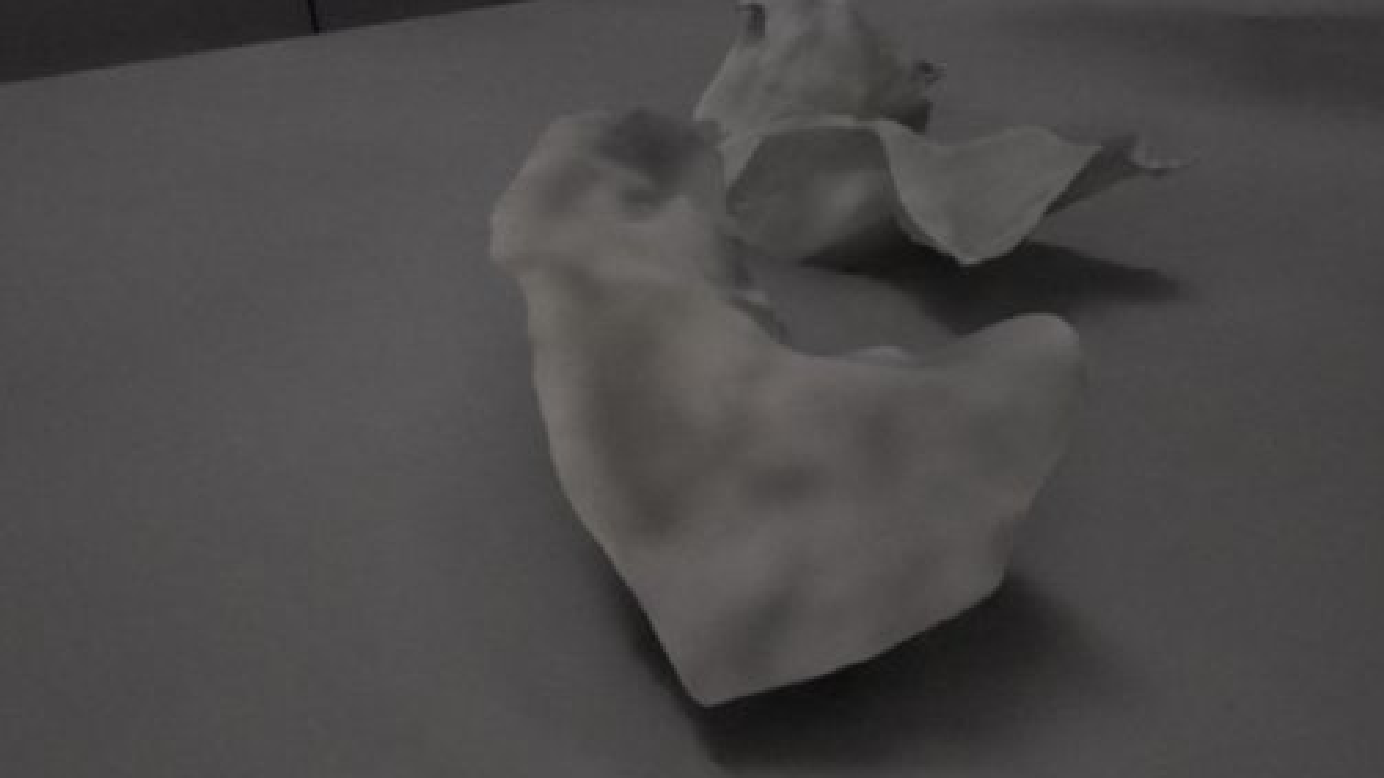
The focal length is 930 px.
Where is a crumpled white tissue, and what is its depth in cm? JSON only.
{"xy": [752, 523], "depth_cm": 6.8}
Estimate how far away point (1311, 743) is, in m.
0.07
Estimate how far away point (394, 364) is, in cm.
13.0
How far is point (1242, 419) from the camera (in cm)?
10.9
